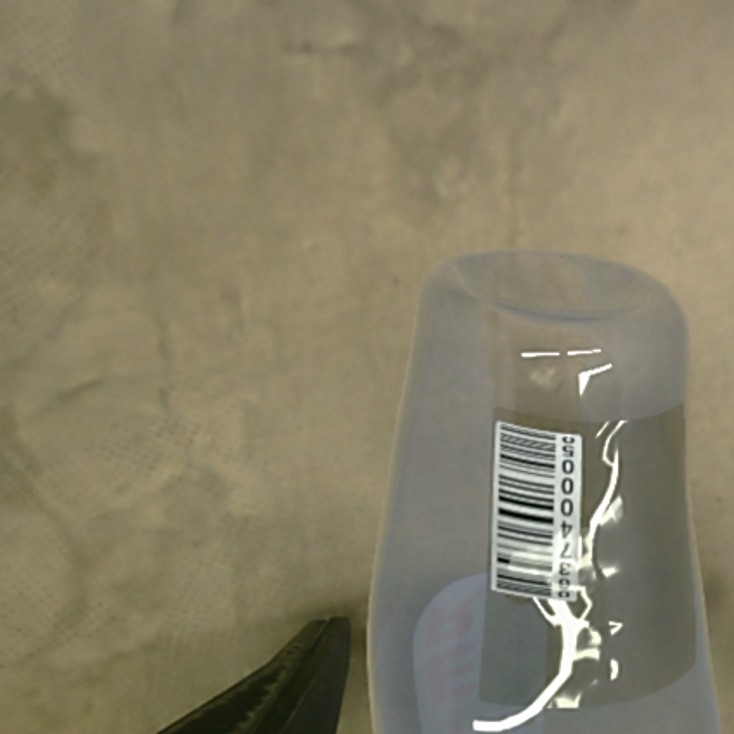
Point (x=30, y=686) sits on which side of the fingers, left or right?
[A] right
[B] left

B

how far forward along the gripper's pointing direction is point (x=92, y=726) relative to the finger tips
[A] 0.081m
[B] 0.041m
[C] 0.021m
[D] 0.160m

C

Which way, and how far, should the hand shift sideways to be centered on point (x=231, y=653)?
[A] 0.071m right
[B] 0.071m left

B

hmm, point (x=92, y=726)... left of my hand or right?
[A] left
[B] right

A

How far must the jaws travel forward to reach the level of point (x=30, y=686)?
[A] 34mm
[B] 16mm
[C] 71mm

B

